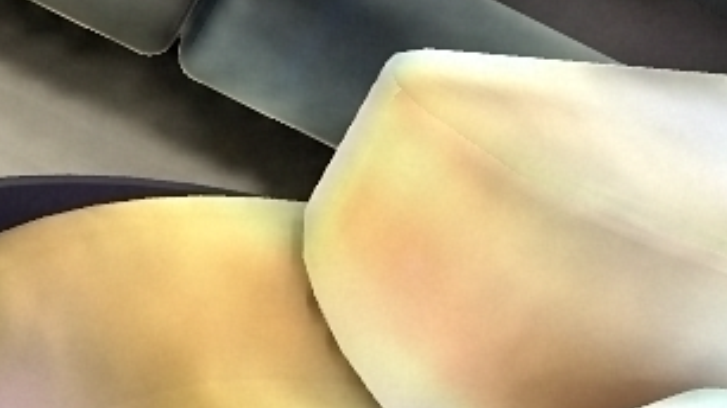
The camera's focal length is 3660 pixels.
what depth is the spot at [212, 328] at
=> 18.7 inches
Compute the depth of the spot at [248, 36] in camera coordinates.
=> 21.0 inches
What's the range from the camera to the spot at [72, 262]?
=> 18.0 inches
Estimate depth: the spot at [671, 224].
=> 18.6 inches
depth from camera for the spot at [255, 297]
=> 18.9 inches
